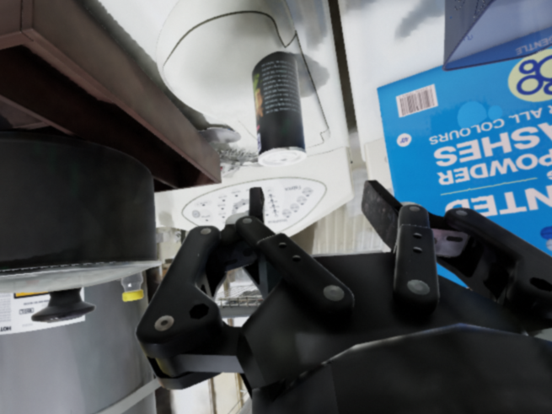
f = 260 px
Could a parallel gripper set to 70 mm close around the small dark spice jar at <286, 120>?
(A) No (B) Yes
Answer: (B) Yes
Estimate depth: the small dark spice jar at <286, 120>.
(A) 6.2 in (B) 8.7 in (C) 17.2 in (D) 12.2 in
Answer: (B) 8.7 in
